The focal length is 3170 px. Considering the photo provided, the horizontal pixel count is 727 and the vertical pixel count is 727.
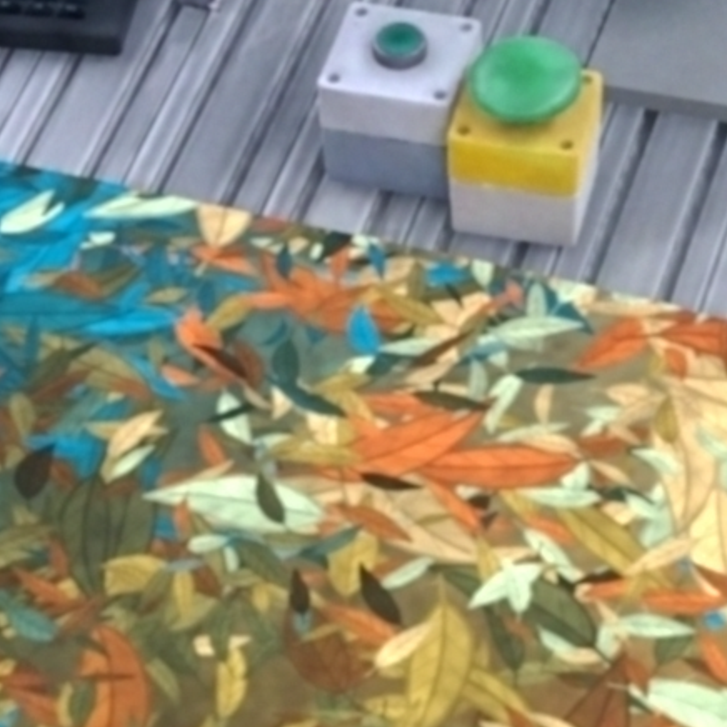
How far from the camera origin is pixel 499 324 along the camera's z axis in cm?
163.3

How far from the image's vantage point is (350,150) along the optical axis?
5.534ft

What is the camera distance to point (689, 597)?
151.0 cm

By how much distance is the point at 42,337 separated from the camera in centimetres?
164.0

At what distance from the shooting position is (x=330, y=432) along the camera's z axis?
158.6 centimetres

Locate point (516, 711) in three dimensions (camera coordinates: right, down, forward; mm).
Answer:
(70, 161, 1467)

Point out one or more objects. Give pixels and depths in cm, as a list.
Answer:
- yellow box (531,177): 163.5 cm

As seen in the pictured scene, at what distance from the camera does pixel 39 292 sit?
1.662 metres

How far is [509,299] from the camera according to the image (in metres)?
1.644

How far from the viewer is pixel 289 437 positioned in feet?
5.195

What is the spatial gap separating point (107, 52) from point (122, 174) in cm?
9.3

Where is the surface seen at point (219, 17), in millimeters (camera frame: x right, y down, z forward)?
(-82, -196, 1802)
